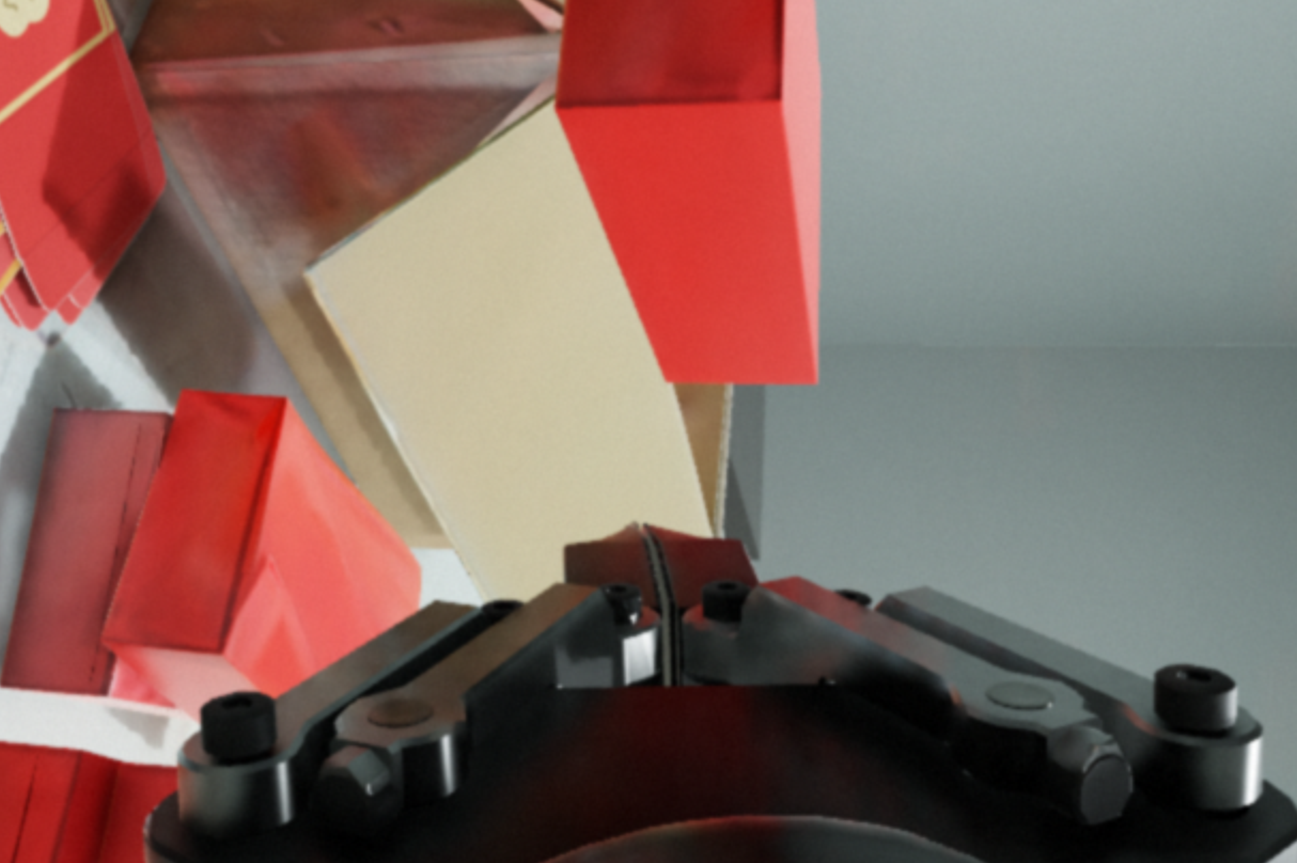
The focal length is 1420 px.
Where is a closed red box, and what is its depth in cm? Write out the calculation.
Pixel: (112, 453)
Endpoints: (96, 702), (146, 410)
Apparent size = √((146 - 96)² + (702 - 410)²) = 296 px
True size ≈ 10.0 cm
Distance = focal length · true size / apparent size = 1420 · 10.0 / 296 = 48.0 cm
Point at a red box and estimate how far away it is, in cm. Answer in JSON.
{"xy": [729, 227], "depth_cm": 31.4}
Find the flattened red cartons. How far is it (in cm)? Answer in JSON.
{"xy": [3, 37], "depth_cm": 47.6}
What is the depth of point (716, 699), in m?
0.14
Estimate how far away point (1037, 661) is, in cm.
12.6
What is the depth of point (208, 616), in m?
0.46
